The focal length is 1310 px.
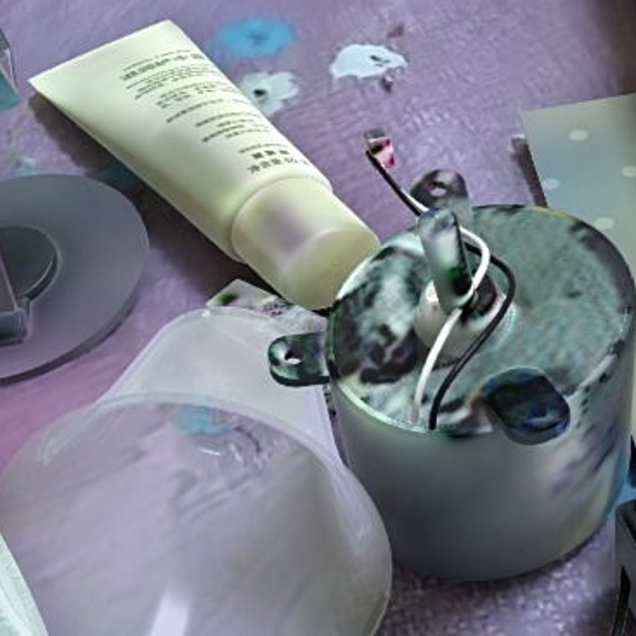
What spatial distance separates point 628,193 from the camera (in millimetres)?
346

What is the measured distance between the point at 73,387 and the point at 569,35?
0.606ft

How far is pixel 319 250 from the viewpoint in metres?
0.325

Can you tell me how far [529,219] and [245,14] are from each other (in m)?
0.196

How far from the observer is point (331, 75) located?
0.407 metres

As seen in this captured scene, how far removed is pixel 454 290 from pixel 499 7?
20.2 cm

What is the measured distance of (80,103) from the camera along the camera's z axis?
402mm

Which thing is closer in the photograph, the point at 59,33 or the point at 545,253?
the point at 545,253

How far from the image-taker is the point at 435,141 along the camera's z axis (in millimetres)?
379

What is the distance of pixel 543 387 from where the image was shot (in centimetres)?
24.2

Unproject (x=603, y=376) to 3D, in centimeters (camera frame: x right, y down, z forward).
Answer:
(5.3, 1.1, 24.6)

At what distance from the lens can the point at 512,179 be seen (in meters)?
0.364

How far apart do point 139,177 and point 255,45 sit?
67 mm

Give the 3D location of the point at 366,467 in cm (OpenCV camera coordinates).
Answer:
(1.0, 3.0, 26.4)

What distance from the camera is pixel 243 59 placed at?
0.423 metres

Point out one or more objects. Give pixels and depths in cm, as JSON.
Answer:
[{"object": "motor", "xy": [480, 418], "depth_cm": 24.2}, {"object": "clear plastic cup", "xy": [139, 534], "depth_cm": 28.7}, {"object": "phone stand", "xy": [40, 271], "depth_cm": 35.9}, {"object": "cream coloured squeeze tube", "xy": [146, 71], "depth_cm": 40.1}]
